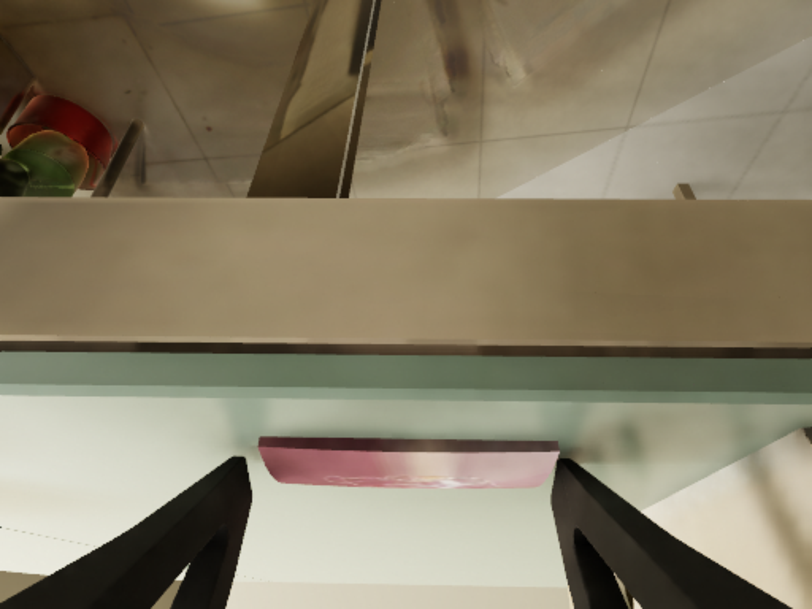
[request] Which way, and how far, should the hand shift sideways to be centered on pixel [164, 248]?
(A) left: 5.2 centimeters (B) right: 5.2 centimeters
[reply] A
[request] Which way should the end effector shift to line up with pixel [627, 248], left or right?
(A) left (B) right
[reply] B
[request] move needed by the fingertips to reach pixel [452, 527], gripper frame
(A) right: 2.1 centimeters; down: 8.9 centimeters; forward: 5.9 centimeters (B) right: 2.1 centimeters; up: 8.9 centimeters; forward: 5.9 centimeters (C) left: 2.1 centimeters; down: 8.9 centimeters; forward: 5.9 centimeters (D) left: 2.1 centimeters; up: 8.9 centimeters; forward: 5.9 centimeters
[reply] A
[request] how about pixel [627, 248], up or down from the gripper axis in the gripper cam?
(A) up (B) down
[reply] A
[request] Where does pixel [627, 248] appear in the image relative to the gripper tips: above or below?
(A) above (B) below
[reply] A
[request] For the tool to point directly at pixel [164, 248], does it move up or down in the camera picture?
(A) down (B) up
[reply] B
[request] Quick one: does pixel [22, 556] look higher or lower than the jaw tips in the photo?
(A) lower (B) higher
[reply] A
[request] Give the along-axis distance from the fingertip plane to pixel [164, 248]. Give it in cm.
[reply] 1.4 centimeters
